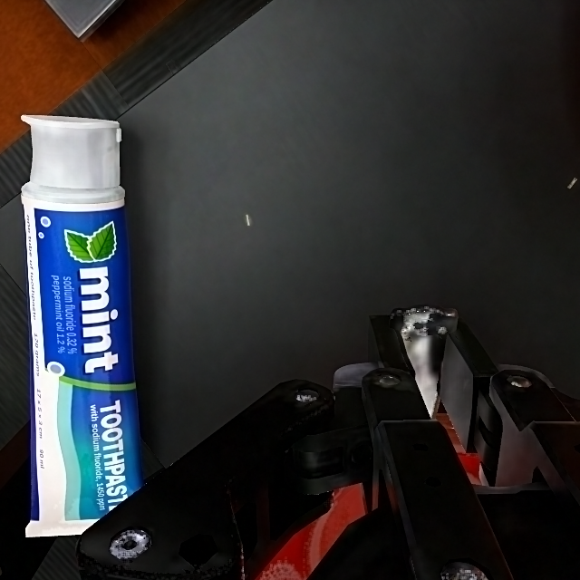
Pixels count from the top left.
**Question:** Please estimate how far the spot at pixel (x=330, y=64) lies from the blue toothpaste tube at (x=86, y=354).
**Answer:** 0.138 meters

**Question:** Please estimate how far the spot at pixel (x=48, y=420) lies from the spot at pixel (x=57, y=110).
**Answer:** 0.840 meters

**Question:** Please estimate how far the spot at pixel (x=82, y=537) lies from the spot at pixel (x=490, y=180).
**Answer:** 0.189 meters

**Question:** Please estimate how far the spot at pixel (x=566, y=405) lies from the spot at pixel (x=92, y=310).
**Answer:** 0.153 meters

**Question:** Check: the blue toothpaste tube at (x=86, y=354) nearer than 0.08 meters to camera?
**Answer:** no

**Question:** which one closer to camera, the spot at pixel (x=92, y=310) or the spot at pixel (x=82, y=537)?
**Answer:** the spot at pixel (x=82, y=537)

